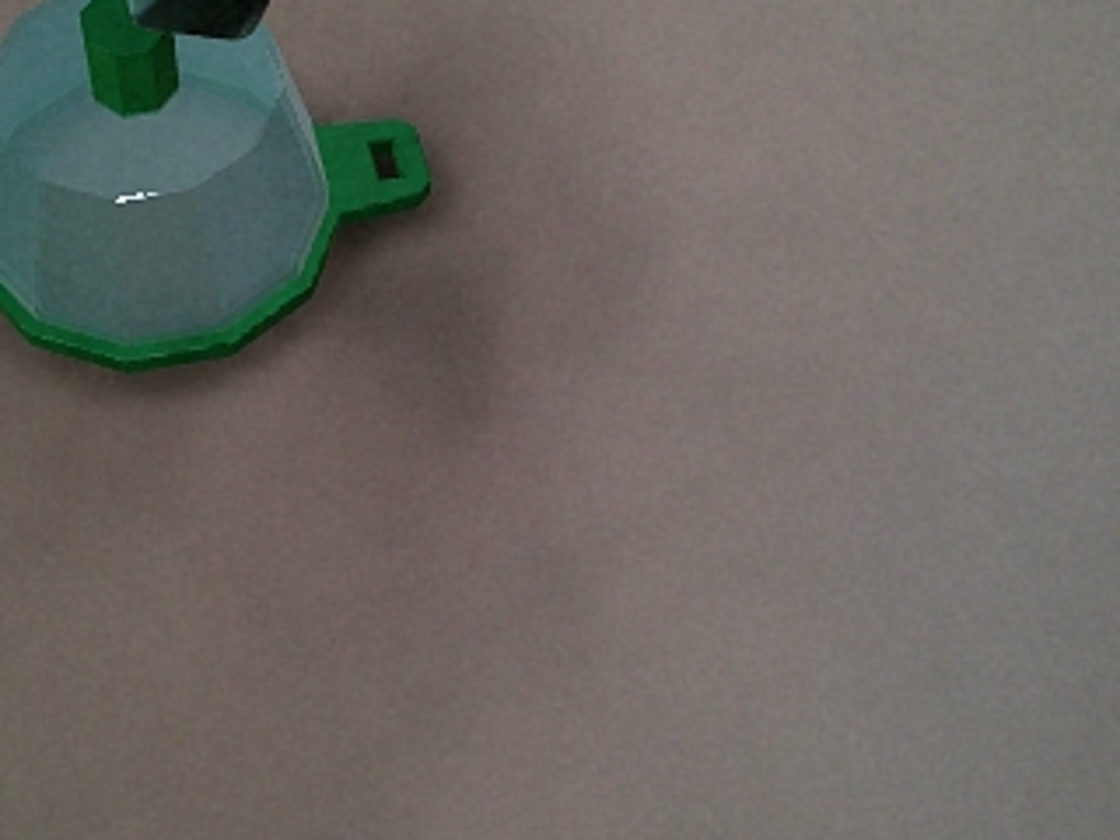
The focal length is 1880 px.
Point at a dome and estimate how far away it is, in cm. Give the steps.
Pixel: (236, 194)
Opposite edges: (54, 352), (272, 32)
Size in the image = √((272 − 54)² + (352 − 32)²) = 387 px
Real size ≈ 7.5 cm
Distance = focal length × real size ÷ size in the image = 1880 × 7.5 ÷ 387 = 36.4 cm
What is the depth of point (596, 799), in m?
0.320
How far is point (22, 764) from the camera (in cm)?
32.0
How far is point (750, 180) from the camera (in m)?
0.395
